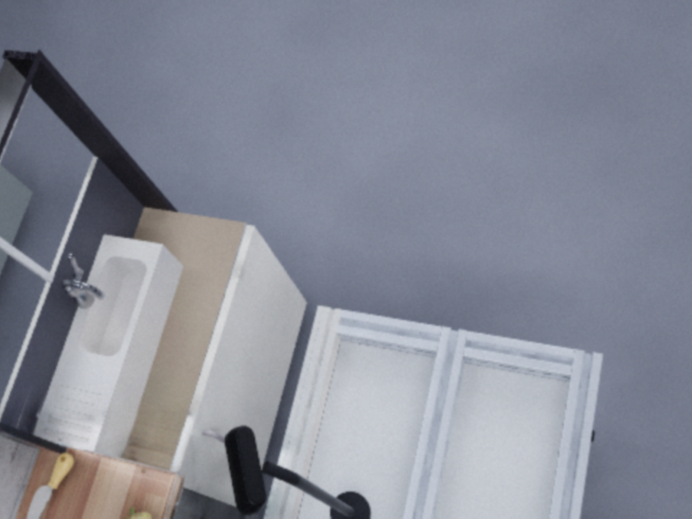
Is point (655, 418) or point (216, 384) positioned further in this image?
point (655, 418)

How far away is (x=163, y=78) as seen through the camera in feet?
7.45

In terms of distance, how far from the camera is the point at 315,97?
2.16 meters

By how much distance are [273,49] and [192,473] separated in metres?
1.20

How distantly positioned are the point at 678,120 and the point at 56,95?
1359 millimetres

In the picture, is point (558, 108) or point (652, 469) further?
point (558, 108)

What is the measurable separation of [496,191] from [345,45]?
0.57 m

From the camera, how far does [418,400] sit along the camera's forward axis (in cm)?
132.8

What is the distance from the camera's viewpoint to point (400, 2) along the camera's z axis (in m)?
2.22

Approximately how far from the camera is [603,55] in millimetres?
2048

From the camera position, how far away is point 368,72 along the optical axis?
7.070 ft

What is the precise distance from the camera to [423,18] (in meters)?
2.19

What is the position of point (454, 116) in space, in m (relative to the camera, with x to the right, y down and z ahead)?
(0.257, -0.340, 2.063)

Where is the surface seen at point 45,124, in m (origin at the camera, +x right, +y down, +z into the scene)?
(-0.806, -0.362, 2.289)

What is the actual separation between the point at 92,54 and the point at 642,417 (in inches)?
65.62

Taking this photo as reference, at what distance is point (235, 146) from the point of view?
214.8 centimetres

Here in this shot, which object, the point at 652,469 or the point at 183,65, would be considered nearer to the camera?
the point at 652,469
